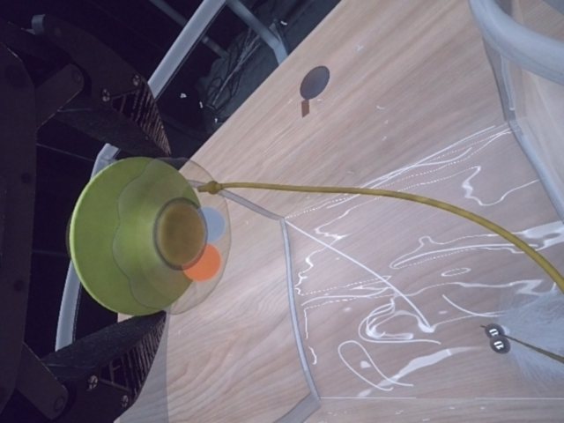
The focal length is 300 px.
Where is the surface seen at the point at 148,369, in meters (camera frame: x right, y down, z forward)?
(-0.064, 0.076, 0.146)

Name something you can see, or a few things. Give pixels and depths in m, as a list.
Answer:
- yellow-green cat toy (159, 257): 0.148 m

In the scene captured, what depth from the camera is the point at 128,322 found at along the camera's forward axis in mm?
155

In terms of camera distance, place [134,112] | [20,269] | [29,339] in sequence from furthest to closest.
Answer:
[29,339] > [134,112] > [20,269]

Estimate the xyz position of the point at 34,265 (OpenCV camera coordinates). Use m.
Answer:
(-1.085, 0.238, 1.331)

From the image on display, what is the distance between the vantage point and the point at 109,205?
0.151 meters

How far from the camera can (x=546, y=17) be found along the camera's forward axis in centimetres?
24.0

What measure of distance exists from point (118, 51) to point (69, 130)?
22.02 inches

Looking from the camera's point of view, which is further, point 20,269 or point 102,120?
point 102,120

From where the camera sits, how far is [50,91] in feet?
0.298

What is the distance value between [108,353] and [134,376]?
23 millimetres

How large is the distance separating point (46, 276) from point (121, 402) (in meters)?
1.601

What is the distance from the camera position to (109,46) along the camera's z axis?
165.5 centimetres

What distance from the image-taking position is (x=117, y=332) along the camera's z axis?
0.142 meters

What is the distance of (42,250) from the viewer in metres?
1.434

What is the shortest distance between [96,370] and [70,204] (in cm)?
184.3

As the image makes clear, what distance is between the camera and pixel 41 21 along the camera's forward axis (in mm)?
89

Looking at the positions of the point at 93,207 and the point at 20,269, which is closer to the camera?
the point at 20,269
